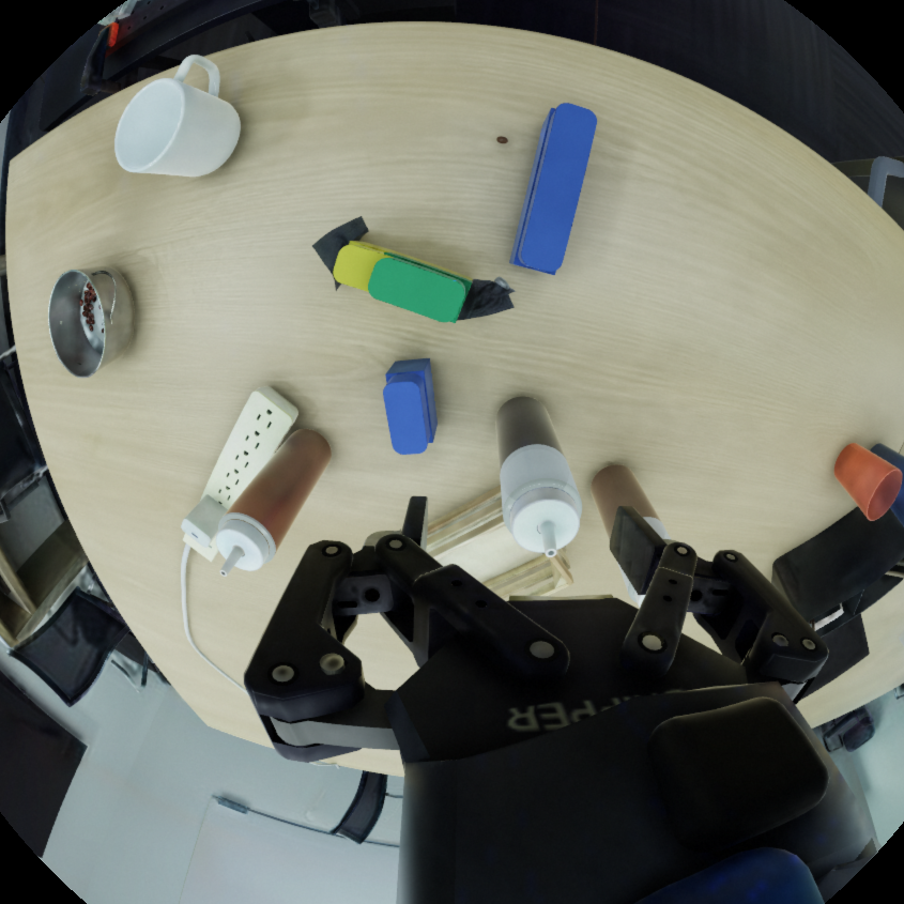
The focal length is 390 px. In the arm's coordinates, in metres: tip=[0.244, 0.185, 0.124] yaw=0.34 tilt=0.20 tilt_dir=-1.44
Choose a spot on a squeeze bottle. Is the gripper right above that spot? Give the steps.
Squeeze bottle: at (541, 453)
Where the gripper would land: (500, 379)
Offset right in the picture ≈ 0.022 m
Offset up in the picture ≈ -0.012 m
Picture right, in the arm's axes = (cos(yaw), sin(yaw)) = (cos(0.34), sin(0.34)) = (0.943, 0.333)
Picture up, in the arm's axes = (-sin(yaw), cos(yaw)) = (-0.333, 0.943)
Move = offset right * picture right + offset up * picture up = 0.022 * (0.943, 0.333) + (-0.012) * (-0.333, 0.943) = (0.025, -0.004) m
New position = tip + move = (0.244, 0.185) + (0.025, -0.004) = (0.269, 0.181) m
Length of the move = sqrt(0.025^2 + (-0.004)^2) = 0.025 m
Lined up (within 0.02 m)? 0.025 >= 0.02, so no
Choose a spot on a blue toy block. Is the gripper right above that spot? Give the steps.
Blue toy block: at (415, 435)
Where the gripper would land: (500, 379)
Offset right in the picture ≈ -0.064 m
Offset up in the picture ≈ -0.032 m
Picture right, in the arm's axes = (cos(yaw), sin(yaw)) = (cos(0.34), sin(0.34)) = (0.943, 0.333)
Picture up, in the arm's axes = (-sin(yaw), cos(yaw)) = (-0.333, 0.943)
Move = offset right * picture right + offset up * picture up = -0.064 * (0.943, 0.333) + (-0.032) * (-0.333, 0.943) = (-0.050, -0.051) m
New position = tip + move = (0.244, 0.185) + (-0.050, -0.051) = (0.194, 0.134) m
Length of the move = sqrt((-0.050)^2 + (-0.051)^2) = 0.071 m
Lined up (within 0.02 m)? 0.071 >= 0.02, so no
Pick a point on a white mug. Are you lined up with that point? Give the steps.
White mug: at (202, 140)
Where the gripper would land: (500, 379)
Offset right in the picture ≈ -0.240 m
Offset up in the picture ≈ 0.211 m
Picture right, in the arm's axes = (cos(yaw), sin(yaw)) = (cos(0.34), sin(0.34)) = (0.943, 0.333)
Picture up, in the arm's axes = (-sin(yaw), cos(yaw)) = (-0.333, 0.943)
Move = offset right * picture right + offset up * picture up = -0.240 * (0.943, 0.333) + 0.211 * (-0.333, 0.943) = (-0.297, 0.119) m
New position = tip + move = (0.244, 0.185) + (-0.297, 0.119) = (-0.053, 0.304) m
Length of the move = sqrt((-0.297)^2 + 0.119^2) = 0.320 m
Lined up (within 0.02 m)? 0.320 >= 0.02, so no
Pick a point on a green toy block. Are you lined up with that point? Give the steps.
Green toy block: at (411, 279)
Where the gripper would land: (500, 379)
Offset right in the picture ≈ -0.067 m
Offset up in the picture ≈ 0.086 m
Picture right, in the arm's axes = (cos(yaw), sin(yaw)) = (cos(0.34), sin(0.34)) = (0.943, 0.333)
Picture up, in the arm's axes = (-sin(yaw), cos(yaw)) = (-0.333, 0.943)
Move = offset right * picture right + offset up * picture up = -0.067 * (0.943, 0.333) + 0.086 * (-0.333, 0.943) = (-0.092, 0.059) m
New position = tip + move = (0.244, 0.185) + (-0.092, 0.059) = (0.152, 0.244) m
Length of the move = sqrt((-0.092)^2 + 0.059^2) = 0.109 m
Lined up (within 0.02 m)? 0.109 >= 0.02, so no
